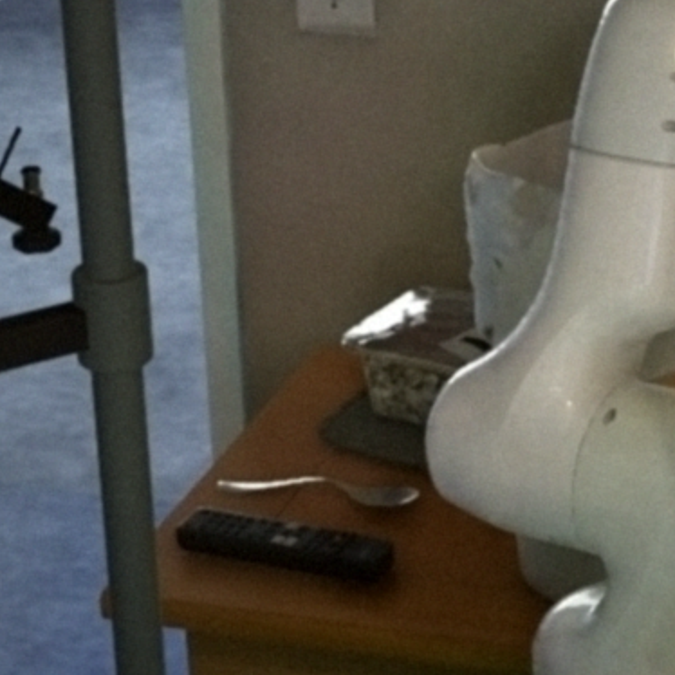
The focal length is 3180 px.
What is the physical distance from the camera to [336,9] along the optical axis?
8.723 ft

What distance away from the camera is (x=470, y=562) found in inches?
93.92

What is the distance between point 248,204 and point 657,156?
94.3cm

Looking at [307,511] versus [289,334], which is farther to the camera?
[289,334]

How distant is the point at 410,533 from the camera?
2.435m

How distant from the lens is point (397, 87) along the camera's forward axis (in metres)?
2.684

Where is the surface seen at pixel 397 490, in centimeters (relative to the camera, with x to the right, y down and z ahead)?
(4.7, 11.9, 248.5)

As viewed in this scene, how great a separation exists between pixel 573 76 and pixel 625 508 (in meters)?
0.798

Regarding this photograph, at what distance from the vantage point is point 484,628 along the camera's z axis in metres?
2.288

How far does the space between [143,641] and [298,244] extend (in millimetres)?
935

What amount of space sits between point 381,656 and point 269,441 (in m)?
0.344

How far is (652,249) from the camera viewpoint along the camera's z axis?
1.882 meters

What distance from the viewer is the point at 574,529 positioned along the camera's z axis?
193.1 cm

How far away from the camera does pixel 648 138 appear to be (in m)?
1.872

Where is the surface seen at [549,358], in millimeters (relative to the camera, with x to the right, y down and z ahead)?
(128, 12, 1919)

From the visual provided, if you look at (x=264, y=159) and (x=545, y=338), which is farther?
(x=264, y=159)

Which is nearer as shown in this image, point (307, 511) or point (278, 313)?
point (307, 511)
